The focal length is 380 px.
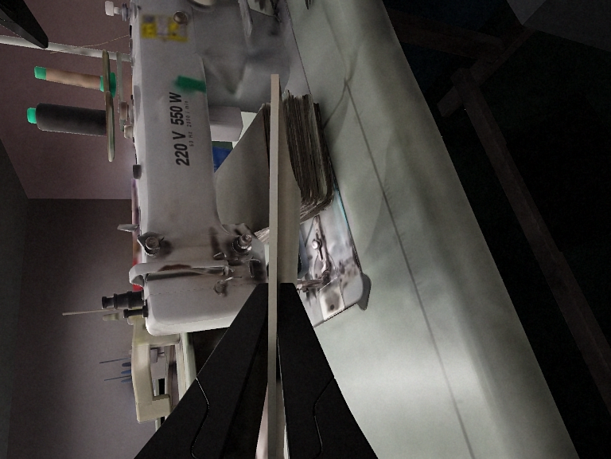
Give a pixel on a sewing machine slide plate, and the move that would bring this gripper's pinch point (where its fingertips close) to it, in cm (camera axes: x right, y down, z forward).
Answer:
(335, 300), offset (4.7, 7.1, 37.5)

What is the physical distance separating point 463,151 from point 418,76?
29.5cm

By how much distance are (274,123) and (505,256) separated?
116.4cm

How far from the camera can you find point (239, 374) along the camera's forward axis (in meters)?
0.078

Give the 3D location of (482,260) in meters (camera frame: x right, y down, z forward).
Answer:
(0.149, 0.026, 0.319)

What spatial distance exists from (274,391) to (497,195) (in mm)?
1179

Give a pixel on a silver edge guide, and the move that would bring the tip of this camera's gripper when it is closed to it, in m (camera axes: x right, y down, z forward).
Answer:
(326, 266), offset (0.037, 0.030, 0.387)

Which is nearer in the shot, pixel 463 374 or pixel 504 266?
pixel 463 374

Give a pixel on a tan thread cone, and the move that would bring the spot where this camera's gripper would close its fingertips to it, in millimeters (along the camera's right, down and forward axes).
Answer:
[83, 81], offset (-439, -317, 655)

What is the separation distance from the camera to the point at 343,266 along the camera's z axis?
0.466 m

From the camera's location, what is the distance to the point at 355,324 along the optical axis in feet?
1.463

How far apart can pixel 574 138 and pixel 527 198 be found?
15.8 cm

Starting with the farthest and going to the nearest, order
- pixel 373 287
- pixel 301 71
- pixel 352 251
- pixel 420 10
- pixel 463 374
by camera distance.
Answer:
pixel 420 10 → pixel 301 71 → pixel 352 251 → pixel 373 287 → pixel 463 374

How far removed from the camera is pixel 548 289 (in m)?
0.983

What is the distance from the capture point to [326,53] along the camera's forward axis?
1.606 feet

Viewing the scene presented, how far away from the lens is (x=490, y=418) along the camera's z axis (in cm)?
28.0

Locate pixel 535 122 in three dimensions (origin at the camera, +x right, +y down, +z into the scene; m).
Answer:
(0.608, -0.284, 1.002)

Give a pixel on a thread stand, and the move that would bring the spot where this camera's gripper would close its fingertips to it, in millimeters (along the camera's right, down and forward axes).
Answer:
[110, 111], offset (-324, -219, 534)

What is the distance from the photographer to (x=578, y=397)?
92.4 cm

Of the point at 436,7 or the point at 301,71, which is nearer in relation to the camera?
the point at 301,71

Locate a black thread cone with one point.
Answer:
[95, 126]

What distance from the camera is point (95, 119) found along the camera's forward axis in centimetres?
67.6
